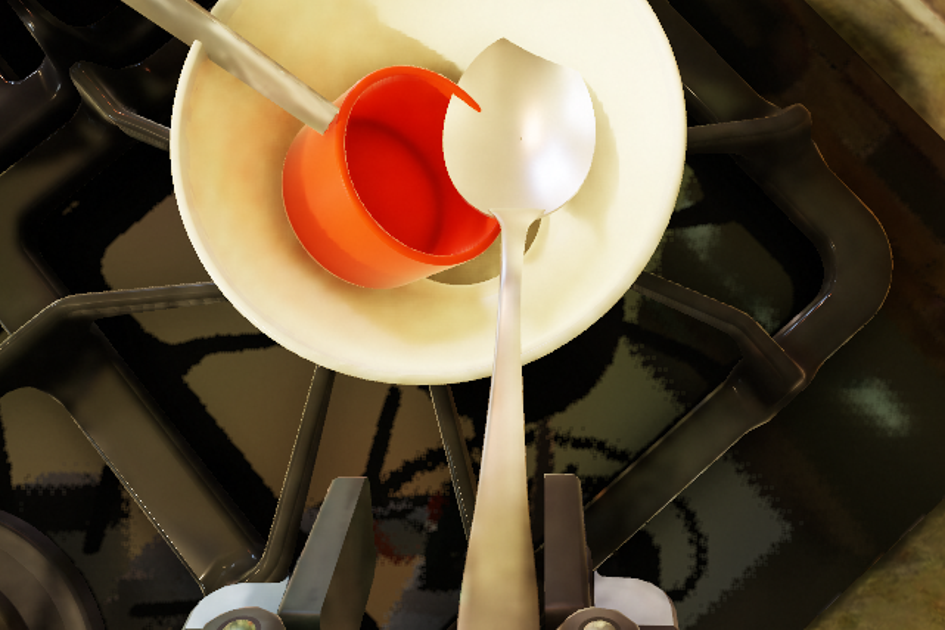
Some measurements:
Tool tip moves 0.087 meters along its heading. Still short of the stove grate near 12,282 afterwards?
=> yes
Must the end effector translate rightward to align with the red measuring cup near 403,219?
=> no
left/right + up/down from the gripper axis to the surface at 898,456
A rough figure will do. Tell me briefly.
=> You'd move 0.13 meters right and 0.06 meters down.
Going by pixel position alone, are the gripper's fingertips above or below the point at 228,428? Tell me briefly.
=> In the image, the gripper's fingertips are below the point at 228,428.
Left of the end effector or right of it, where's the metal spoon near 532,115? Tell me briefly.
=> Should be right.
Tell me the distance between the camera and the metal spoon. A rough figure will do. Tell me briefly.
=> Close to 0.24 meters.
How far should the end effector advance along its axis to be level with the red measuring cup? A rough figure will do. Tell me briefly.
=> Roughly 0.11 meters ahead of the tips.
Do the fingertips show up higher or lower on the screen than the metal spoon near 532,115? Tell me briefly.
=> The fingertips are lower in the photo.
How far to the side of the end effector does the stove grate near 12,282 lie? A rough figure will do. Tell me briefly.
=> About 0.16 meters left.
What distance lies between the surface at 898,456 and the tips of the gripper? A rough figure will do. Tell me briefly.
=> Roughly 0.19 meters.
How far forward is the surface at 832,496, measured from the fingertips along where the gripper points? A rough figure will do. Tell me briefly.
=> Roughly 0.12 meters.
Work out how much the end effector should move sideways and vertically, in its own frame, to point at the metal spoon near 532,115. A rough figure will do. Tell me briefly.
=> Move the gripper 0.01 meters right and 0.05 meters up.
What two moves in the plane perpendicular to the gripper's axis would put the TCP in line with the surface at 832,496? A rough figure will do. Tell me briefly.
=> You'd move 0.11 meters right and 0.08 meters down.
